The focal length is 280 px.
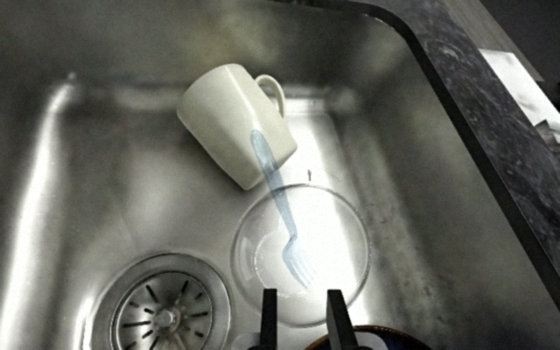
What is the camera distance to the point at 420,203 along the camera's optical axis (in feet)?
0.993

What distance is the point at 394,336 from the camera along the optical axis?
0.842 ft

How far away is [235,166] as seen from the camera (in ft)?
0.932

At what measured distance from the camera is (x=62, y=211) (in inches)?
10.18

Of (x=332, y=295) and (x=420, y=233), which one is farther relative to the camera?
(x=420, y=233)

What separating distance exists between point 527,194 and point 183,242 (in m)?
0.306

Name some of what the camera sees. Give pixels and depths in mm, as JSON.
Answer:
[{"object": "cream mug", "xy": [233, 118], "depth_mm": 265}]

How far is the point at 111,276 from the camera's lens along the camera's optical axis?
0.250m

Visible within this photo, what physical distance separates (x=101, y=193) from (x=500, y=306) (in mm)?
375

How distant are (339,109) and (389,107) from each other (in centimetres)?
8.2

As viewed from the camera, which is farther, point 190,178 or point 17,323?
point 190,178

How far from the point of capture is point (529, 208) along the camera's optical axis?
0.702 ft

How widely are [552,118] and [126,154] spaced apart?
70.3cm

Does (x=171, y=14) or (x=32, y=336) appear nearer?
(x=32, y=336)

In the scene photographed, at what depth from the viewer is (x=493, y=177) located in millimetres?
228

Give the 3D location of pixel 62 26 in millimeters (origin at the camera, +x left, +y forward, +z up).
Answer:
(208, 265, 142)

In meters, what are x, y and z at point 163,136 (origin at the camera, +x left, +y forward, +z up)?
(0.136, 0.323, 0.045)

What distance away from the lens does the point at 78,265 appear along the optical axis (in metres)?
0.244
